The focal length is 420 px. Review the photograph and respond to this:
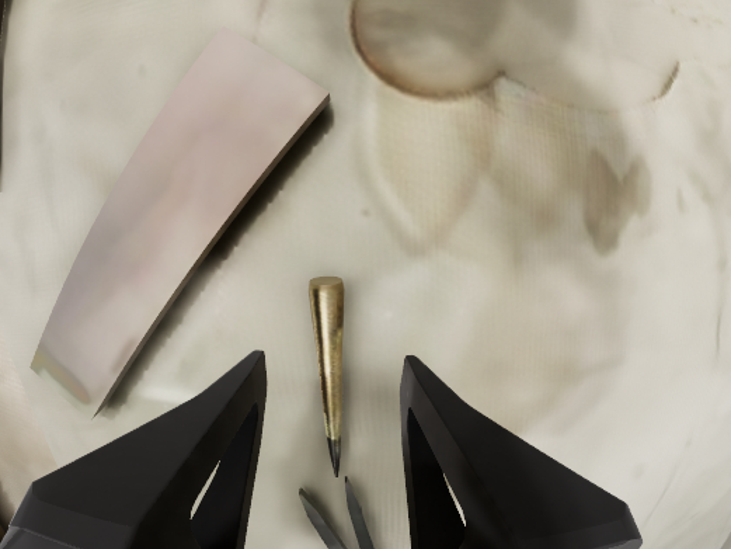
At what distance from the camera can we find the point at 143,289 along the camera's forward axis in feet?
0.618

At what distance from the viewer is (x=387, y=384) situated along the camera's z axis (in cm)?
22.8

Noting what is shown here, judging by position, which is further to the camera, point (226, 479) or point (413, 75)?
point (413, 75)

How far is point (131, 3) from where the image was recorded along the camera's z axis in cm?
17.2

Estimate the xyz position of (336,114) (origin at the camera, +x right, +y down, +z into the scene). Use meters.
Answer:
(-0.014, -0.077, 0.195)

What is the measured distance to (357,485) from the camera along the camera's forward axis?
0.243m

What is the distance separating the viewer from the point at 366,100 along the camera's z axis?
0.194 m

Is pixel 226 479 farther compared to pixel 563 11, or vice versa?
pixel 563 11

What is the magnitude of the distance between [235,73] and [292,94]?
2.9 cm

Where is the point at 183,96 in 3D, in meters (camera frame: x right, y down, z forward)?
(-0.083, -0.082, 0.170)

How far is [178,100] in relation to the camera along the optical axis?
170 mm

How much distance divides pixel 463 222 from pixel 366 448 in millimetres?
140

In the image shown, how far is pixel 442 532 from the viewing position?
0.086 m

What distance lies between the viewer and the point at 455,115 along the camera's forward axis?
198mm

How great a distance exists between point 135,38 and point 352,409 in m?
0.237

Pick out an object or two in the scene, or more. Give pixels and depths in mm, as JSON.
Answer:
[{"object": "dark grey dividers", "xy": [317, 517], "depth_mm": 238}, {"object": "pink block", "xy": [121, 267], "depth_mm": 185}]

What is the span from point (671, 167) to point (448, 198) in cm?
15.1
